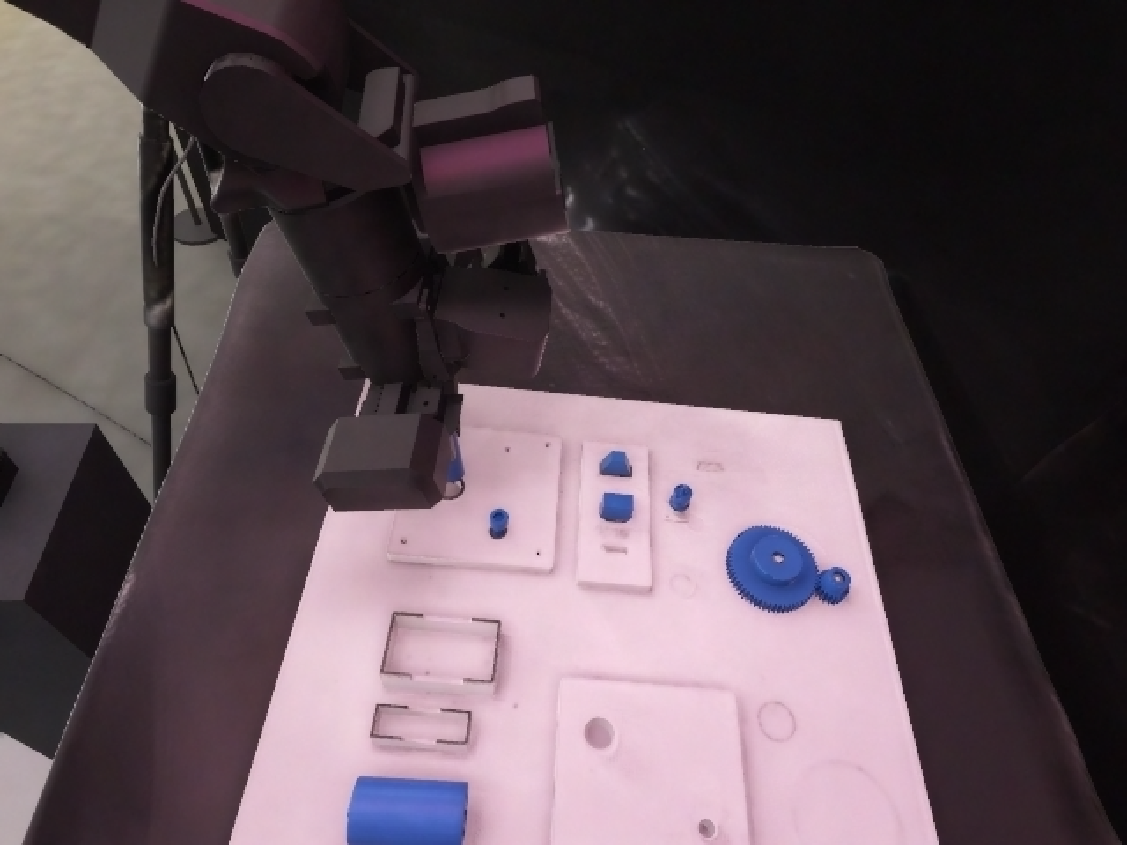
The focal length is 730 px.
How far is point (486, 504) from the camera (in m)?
0.51
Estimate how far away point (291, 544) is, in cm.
49.4
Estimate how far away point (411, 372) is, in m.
0.38
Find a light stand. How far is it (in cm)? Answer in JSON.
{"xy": [154, 127], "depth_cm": 63.9}
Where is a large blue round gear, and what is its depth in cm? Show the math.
Pixel: (786, 595)
Edge pixels: (737, 535), (806, 603)
Size in pixels = √((806 − 737)² + (603 − 535)²) = 97 px
Physical size ≈ 6.2 cm
Distance from the camera = focal length × physical size ÷ size in pixels = 730 × 6.2 ÷ 97 = 46.7 cm
